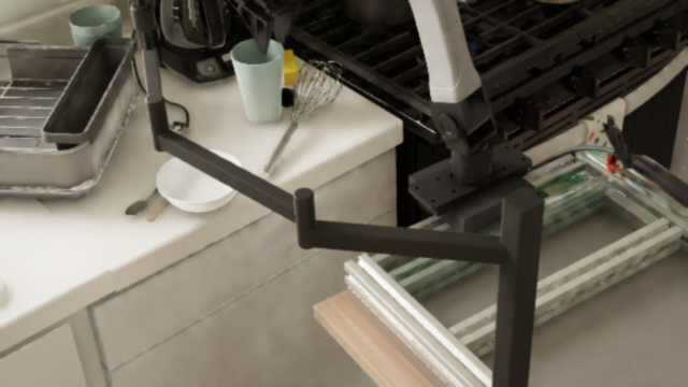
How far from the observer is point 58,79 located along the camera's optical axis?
74.63 inches

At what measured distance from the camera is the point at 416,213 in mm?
1965

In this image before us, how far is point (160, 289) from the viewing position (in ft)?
5.392

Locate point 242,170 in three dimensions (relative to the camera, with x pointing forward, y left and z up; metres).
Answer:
(1.211, 0.114, 0.026)

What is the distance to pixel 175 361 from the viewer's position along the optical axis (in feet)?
5.711

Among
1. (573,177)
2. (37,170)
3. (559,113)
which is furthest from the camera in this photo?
(559,113)

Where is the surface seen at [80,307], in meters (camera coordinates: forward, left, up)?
(1.552, 0.380, -0.165)

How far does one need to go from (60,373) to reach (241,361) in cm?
35.4

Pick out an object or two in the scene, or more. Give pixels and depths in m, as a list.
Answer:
- metal whisk (275, 158): 1.732 m
- mint cup (261, 82): 1.775 m

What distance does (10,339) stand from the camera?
1.492 meters

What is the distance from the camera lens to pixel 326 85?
1934mm

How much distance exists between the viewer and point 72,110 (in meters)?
1.700

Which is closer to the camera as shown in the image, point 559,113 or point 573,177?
point 573,177

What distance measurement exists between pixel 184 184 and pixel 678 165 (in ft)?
4.404

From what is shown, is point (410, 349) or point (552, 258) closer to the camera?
point (410, 349)

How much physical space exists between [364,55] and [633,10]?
0.532m

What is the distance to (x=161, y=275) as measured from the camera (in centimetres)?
163.1

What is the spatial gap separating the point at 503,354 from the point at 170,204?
0.666m
